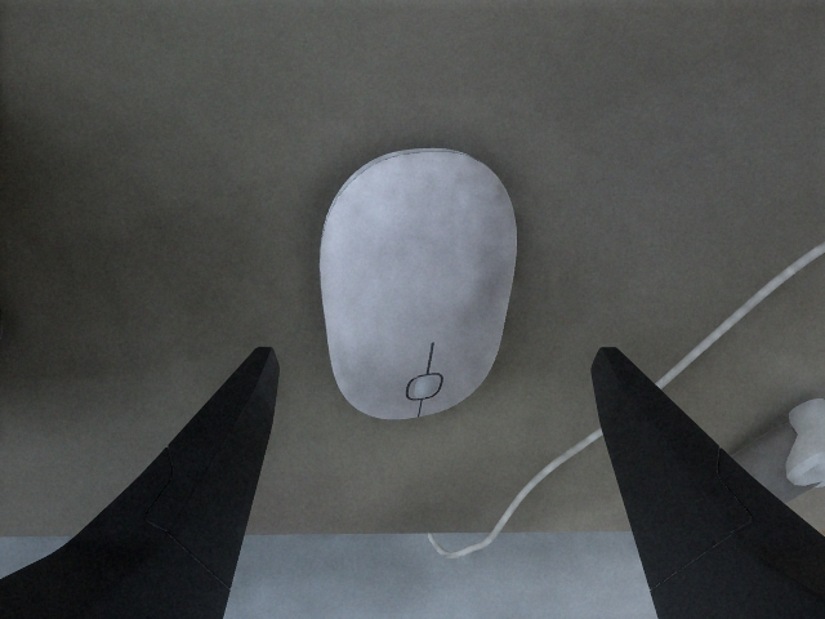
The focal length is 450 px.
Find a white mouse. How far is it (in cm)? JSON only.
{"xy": [397, 261], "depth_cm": 10.8}
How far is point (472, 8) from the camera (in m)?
0.102
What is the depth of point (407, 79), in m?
0.109
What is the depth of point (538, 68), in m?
0.114
